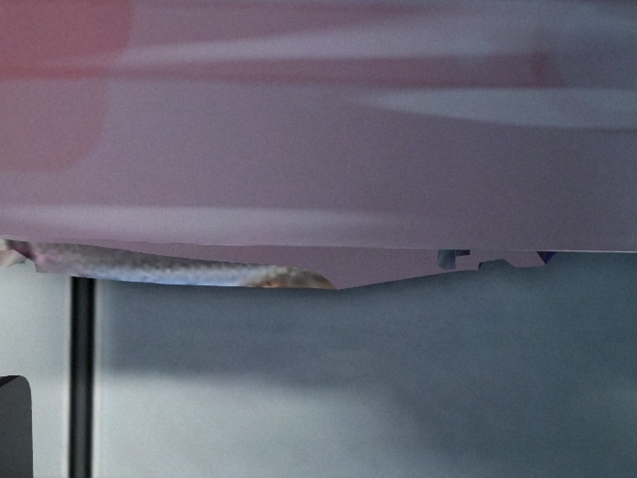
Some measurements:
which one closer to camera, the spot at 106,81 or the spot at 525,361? spot at 106,81
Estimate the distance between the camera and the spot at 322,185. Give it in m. 0.13
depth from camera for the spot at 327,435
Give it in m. 0.16
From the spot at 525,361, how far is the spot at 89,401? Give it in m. 0.10
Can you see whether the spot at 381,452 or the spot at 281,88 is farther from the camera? spot at 381,452
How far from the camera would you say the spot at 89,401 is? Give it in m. 0.16
